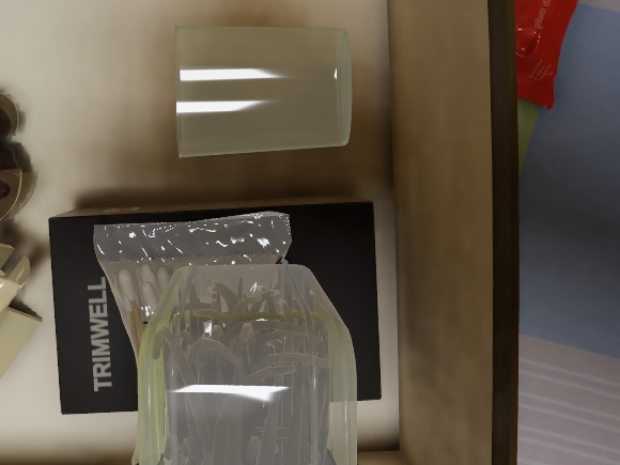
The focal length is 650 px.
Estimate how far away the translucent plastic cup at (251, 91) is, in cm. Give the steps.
Real size ≈ 7.1 cm
Edges: (174, 91), (351, 91)
Apparent size = 351 - 174 = 177 px
Depth = focal length * real size / apparent size = 650 * 7.1 / 177 = 26.1 cm
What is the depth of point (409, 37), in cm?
25.6
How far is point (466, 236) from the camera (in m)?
0.205
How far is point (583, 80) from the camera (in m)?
0.289
